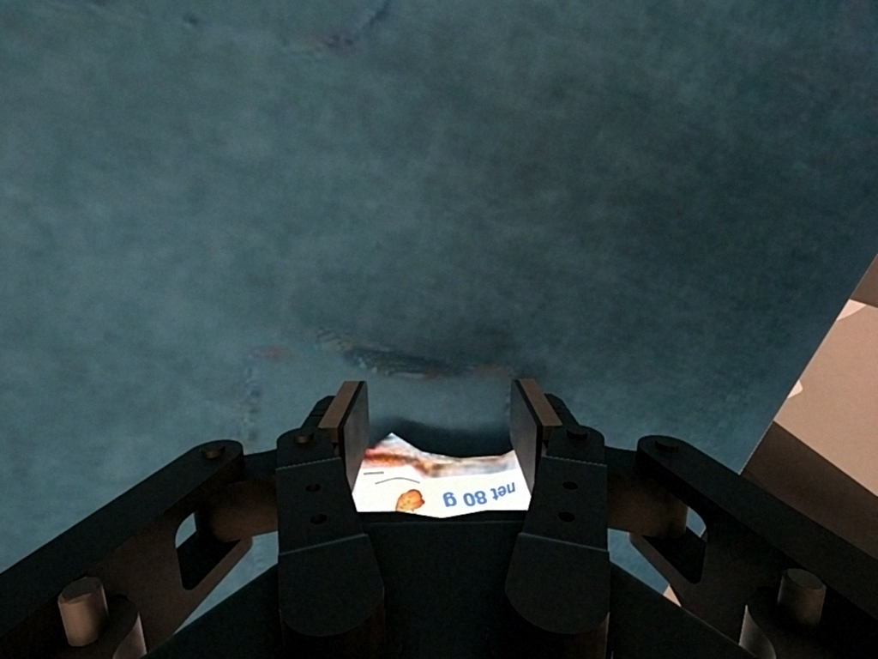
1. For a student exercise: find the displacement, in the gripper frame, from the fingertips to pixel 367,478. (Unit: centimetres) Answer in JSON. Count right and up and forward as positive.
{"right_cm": -2.9, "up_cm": -4.1, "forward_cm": 2.9}
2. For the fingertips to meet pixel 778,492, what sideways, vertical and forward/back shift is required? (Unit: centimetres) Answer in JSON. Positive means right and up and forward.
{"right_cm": 26.5, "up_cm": -14.9, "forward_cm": 18.3}
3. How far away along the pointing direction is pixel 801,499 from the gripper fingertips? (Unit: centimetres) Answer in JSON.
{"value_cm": 18.1}
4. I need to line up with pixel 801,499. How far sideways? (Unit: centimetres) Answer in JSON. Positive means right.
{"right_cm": 28.2}
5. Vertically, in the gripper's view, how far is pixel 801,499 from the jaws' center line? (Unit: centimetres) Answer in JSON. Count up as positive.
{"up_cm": -15.4}
